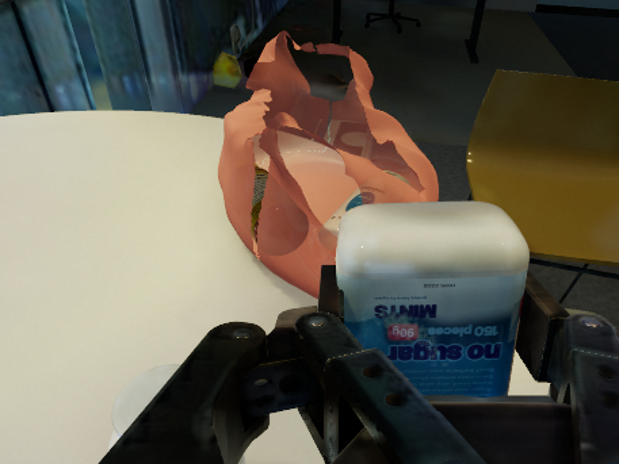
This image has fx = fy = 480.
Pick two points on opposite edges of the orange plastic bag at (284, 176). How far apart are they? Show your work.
Actual span ≈ 15.6 cm
Opposite edges: (230, 221), (372, 105)
Apparent span = √((372 − 230)² + (221 − 105)²) = 183 px
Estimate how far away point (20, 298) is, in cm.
37.8
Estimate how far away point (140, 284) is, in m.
0.393
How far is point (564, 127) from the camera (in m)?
1.215
